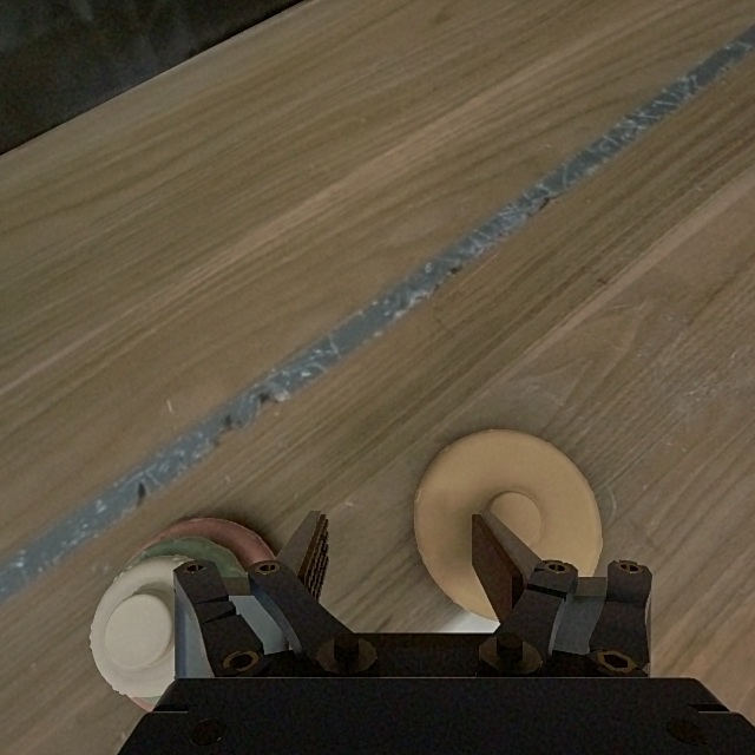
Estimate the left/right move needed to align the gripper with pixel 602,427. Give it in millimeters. Right 118 mm.
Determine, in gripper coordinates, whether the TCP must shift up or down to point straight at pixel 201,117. Up.
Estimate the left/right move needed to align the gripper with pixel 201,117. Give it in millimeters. Left 138 mm.
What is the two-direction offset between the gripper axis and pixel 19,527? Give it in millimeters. Left 199 mm and down 19 mm.
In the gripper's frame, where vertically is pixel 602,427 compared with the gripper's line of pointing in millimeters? Up 32 mm.
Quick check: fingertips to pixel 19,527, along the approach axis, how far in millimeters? Around 61 mm.
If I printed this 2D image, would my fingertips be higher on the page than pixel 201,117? No.
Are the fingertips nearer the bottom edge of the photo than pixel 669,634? No.
